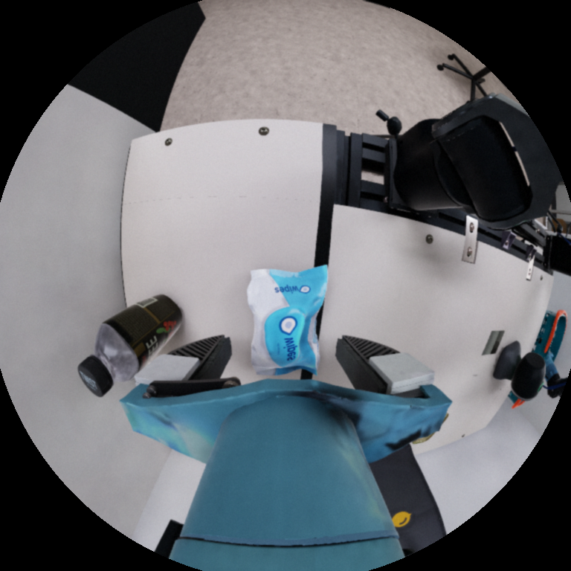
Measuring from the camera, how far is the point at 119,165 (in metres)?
0.200

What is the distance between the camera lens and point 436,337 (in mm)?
269

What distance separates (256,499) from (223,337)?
0.154m

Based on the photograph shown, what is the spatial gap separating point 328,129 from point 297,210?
0.117 m

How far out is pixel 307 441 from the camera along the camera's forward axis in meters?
0.042

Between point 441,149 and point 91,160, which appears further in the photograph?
point 91,160

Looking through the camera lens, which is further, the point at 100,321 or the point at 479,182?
the point at 100,321

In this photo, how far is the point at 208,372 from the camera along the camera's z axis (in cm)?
11.6

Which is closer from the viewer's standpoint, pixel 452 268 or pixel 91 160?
pixel 91 160

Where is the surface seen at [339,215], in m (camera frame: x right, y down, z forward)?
(0.065, -0.084, 0.231)

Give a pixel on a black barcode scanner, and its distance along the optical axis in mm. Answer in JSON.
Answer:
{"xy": [505, 357], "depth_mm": 255}

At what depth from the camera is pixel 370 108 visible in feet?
2.603

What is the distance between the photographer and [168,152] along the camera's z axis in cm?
21.2

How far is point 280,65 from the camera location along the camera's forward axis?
72.8 cm

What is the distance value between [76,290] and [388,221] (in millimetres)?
417

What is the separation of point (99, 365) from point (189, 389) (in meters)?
0.141

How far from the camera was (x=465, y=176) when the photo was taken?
99 millimetres

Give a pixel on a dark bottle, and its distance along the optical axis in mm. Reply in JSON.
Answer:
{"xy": [138, 346], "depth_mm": 164}

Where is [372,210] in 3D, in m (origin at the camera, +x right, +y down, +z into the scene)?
(0.111, -0.096, 0.232)
